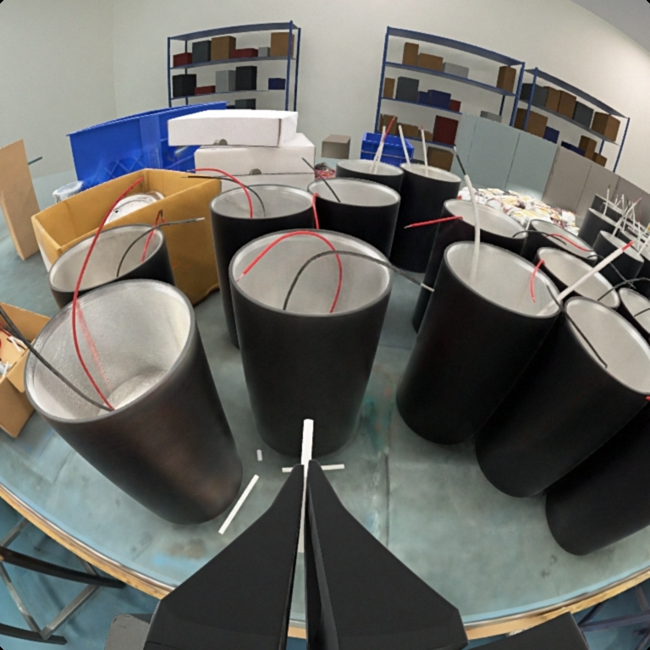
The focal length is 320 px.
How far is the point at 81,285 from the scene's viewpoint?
0.680ft

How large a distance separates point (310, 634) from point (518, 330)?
18.4 cm

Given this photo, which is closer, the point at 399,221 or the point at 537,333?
the point at 537,333

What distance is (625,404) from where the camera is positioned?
12.2 centimetres

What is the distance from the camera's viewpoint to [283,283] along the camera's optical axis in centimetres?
23.5

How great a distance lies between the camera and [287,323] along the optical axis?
147 mm

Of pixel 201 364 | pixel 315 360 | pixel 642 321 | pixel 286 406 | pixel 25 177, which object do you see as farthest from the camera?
pixel 25 177

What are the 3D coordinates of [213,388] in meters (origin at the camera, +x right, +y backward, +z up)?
(-0.061, -0.163, -0.035)

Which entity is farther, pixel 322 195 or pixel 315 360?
pixel 322 195

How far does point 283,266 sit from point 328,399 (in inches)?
3.95

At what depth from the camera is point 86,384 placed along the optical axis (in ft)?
0.519

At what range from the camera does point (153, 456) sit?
0.119 meters

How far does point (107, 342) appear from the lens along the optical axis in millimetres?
168

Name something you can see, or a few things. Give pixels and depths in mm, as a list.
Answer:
- white cardboard box (223, 134): 442 mm
- black cylinder (463, 344): 193 mm

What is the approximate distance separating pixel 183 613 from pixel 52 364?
0.162m

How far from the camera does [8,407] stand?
19.5cm

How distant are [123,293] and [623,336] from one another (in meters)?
0.356

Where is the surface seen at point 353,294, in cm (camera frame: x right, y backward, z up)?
(2.1, -23.2, 2.3)
